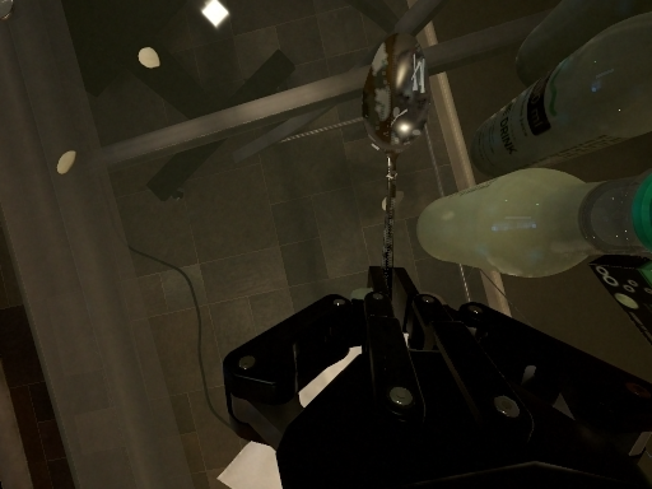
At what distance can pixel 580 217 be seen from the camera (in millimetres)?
83

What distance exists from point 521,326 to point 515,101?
13.6 cm

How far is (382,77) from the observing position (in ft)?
0.567

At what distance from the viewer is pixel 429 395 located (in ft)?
0.246

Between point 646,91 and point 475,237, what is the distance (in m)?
0.078

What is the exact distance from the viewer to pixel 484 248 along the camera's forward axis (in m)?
0.119

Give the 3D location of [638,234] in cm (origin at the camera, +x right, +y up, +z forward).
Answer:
(7.7, 0.2, 6.7)

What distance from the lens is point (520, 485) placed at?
31 mm

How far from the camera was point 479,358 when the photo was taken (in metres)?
0.081

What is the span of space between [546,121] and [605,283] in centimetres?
15.7

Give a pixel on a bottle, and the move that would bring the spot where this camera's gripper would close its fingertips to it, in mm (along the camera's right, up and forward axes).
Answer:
(503, 226), offset (34, 30, -59)

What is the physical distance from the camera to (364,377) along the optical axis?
0.266 ft

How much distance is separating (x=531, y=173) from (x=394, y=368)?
0.097 meters

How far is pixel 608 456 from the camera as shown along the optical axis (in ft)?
0.202

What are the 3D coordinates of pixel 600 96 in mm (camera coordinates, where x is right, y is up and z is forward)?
(112, 60, 110)

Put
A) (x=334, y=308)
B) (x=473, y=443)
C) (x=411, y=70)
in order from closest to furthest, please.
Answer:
(x=473, y=443)
(x=334, y=308)
(x=411, y=70)

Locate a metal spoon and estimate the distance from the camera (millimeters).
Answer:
[394,98], 179 millimeters

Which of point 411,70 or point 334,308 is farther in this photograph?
point 411,70

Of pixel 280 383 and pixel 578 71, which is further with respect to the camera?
pixel 578 71
